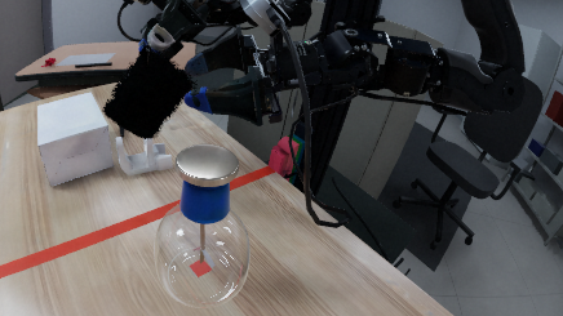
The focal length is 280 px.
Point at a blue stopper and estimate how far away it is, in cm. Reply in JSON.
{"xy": [200, 190], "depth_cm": 19.2}
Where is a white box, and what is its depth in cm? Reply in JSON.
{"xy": [80, 146], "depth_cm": 35.5}
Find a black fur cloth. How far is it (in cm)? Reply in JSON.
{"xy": [140, 112], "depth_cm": 30.0}
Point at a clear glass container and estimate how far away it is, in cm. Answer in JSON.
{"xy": [214, 270], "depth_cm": 21.4}
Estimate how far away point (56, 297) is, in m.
0.22
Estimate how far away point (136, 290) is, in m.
0.26
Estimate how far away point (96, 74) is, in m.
0.77
